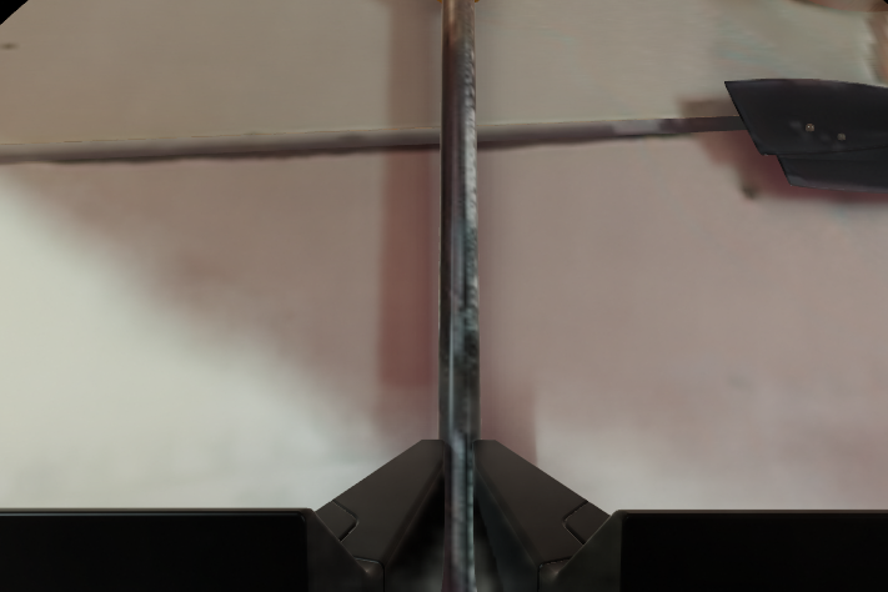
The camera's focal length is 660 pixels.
Q: How much should the claw move across and up or down to aim at the black strip at [797, 126]?
(A) right by 7.7 centimetres; up by 6.0 centimetres (B) right by 7.7 centimetres; down by 6.0 centimetres (C) left by 7.7 centimetres; down by 6.0 centimetres (D) left by 7.7 centimetres; up by 6.0 centimetres
A: A
Q: How far away along the pointing direction is the black strip at [797, 126] from the gripper fingertips?
(A) 8.5 centimetres (B) 4.4 centimetres
A: B
